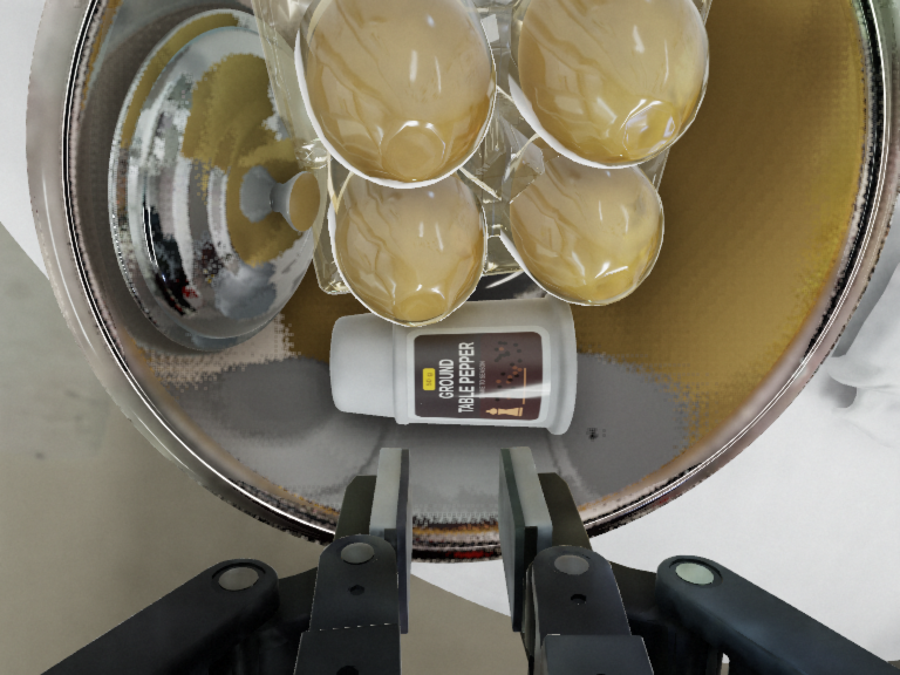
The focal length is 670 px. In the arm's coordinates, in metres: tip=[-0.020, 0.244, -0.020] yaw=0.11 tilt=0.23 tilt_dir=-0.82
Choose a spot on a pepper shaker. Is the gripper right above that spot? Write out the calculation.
Pepper shaker: at (536, 349)
Spot straight below the gripper: (435, 387)
Gap right in the picture ≈ 0.028 m
Gap up in the picture ≈ 0.010 m
Picture right, in the arm's axes = (cos(yaw), sin(yaw)) = (cos(0.11), sin(0.11)) = (0.994, 0.110)
Picture up, in the arm's axes = (-sin(yaw), cos(yaw)) = (-0.110, 0.994)
Move = gap right · picture right + gap up · picture up = 0.028 · (0.994, 0.110) + 0.010 · (-0.110, 0.994) = (0.027, 0.013) m
Target = tip + move = (-0.020, 0.244) + (0.027, 0.013) = (0.007, 0.257) m
Length of the move = √(0.027² + 0.013²) = 0.030 m
Lined up (within 0.02 m)? 0.030 ≥ 0.02, so no
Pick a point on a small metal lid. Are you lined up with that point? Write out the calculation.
Small metal lid: at (210, 206)
Spot straight below the gripper: (435, 387)
Gap right in the picture ≈ -0.053 m
Gap up in the picture ≈ 0.055 m
Picture right, in the arm's axes = (cos(yaw), sin(yaw)) = (cos(0.11), sin(0.11)) = (0.994, 0.110)
Picture up, in the arm's axes = (-sin(yaw), cos(yaw)) = (-0.110, 0.994)
Move = gap right · picture right + gap up · picture up = -0.053 · (0.994, 0.110) + 0.055 · (-0.110, 0.994) = (-0.059, 0.049) m
Target = tip + move = (-0.020, 0.244) + (-0.059, 0.049) = (-0.079, 0.293) m
Length of the move = √((-0.059)² + 0.049²) = 0.077 m
Lined up (within 0.02 m)? 0.077 ≥ 0.02, so no
